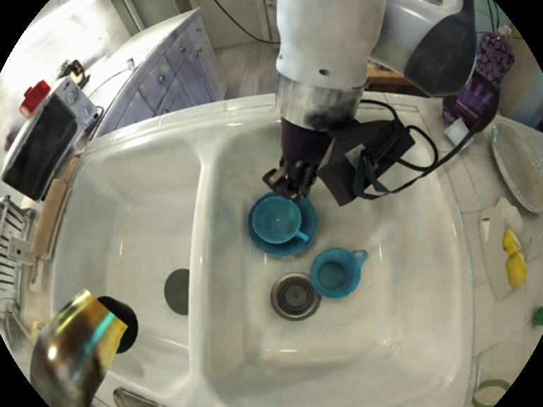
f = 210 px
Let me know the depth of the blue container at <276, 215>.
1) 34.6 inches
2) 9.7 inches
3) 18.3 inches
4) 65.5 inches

3

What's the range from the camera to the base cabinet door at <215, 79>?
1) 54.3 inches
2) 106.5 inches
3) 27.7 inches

1

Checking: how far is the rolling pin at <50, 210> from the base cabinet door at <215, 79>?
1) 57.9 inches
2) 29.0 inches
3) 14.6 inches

1

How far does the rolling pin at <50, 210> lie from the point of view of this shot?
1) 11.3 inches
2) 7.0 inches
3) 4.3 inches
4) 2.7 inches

1

